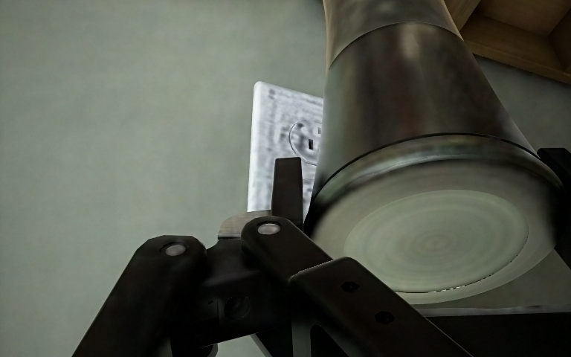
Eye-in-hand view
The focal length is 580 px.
How far is pixel 111,213 from me, looking through this camera?
A) 0.374 metres
B) 0.223 metres
Answer: B)
How far into the scene is pixel 479,322, counting from the camera?
A) 0.153 metres
B) 0.094 metres
Answer: B)
How far back from the lens is pixel 484,44?
A) 0.396 metres
B) 0.701 metres
Answer: A)
Guess how far pixel 193,212 is from the lens.
A) 0.837 metres
B) 0.126 metres
C) 0.445 metres
D) 0.237 metres
Answer: D)
